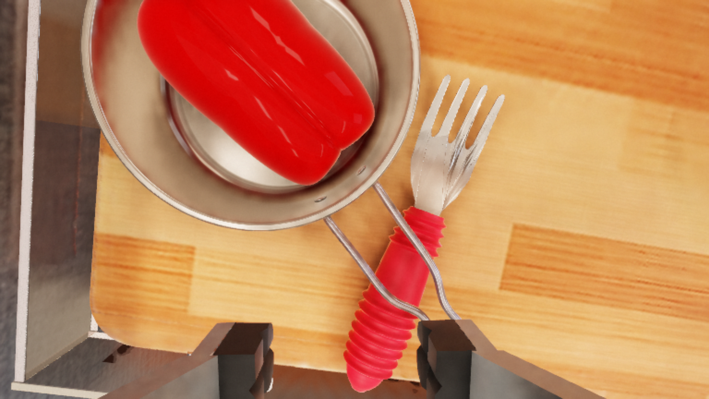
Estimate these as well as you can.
How far from the camera would you say the red bell pepper located at (275, 107) is? 8.0 cm
Please determine how far apart the red bell pepper located at (275, 107) and the red handled fork located at (438, 189) are. 7.4 cm
Is the spot at (99, 90) further away from the camera than the spot at (16, 297)? no
From the camera, how far is the red handled fork located at (438, 189)? 12.4 cm
Say which is more distant from the camera: the spot at (503, 364) or the spot at (434, 247). the spot at (434, 247)
What is the depth value of the spot at (174, 126)? 11.8 cm
Could you estimate how far the spot at (333, 42) is from the camera? 11.9 cm
